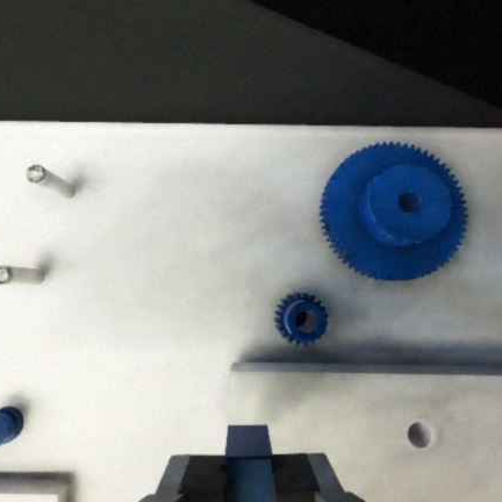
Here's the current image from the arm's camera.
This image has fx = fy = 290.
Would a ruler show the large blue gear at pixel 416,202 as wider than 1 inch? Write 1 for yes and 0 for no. 1
